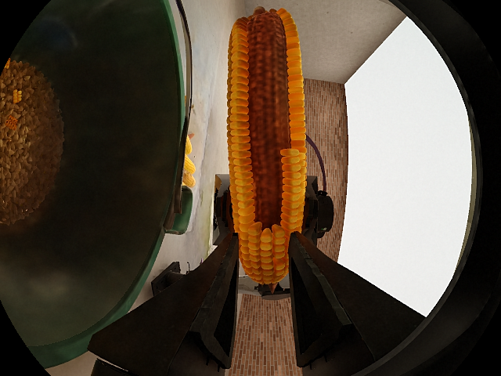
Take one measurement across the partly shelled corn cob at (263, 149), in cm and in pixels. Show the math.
Actual span ≈ 4.5 cm
Edge pixels: (227, 151), (305, 148)
Span in pixels = √((305 − 227)² + (151 − 148)²) = 78 px
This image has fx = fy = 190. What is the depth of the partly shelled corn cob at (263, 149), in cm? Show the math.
Depth = focal length × actual span ÷ span in pixels = 190 × 4.5 ÷ 78 = 11.0 cm
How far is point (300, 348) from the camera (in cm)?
5.8
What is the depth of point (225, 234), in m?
0.130
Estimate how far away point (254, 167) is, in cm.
10.4
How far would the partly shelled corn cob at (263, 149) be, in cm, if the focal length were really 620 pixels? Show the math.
Depth = focal length × actual span ÷ span in pixels = 620 × 4.5 ÷ 78 = 35.8 cm
